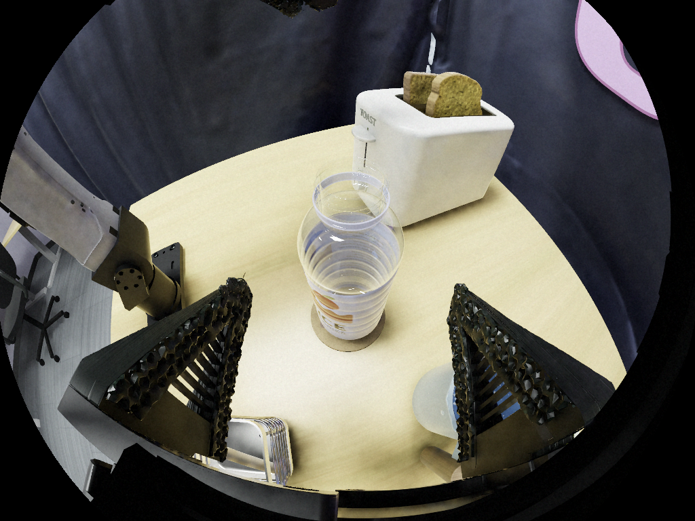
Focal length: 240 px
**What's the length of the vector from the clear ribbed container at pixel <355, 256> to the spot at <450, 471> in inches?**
7.0 inches.

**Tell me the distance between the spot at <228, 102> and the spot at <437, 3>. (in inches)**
27.1 inches.

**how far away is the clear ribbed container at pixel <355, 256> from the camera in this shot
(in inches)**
5.3 inches.

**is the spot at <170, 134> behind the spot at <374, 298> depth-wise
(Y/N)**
Y.

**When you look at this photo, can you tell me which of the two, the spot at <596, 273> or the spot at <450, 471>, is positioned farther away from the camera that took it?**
The spot at <596, 273>.

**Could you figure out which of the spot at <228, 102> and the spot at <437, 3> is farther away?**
The spot at <228, 102>.

